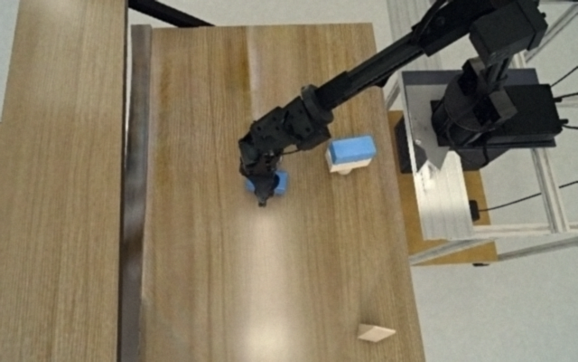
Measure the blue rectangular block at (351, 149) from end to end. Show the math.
True size ≈ 6.5 cm
Opposite edges: (329, 153), (374, 145)
Size in the image = √((374 - 329)² + (153 - 145)²) = 46 px
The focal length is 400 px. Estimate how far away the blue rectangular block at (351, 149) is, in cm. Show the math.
Distance from the camera = focal length × true size / size in the image = 400 × 6.5 / 46 = 56.5 cm
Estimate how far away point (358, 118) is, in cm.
68.9
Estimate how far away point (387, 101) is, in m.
1.213
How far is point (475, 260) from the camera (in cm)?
118.0
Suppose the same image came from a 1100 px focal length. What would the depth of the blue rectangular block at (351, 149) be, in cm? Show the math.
Distance from the camera = focal length × true size / size in the image = 1100 × 6.5 / 46 = 155.4 cm
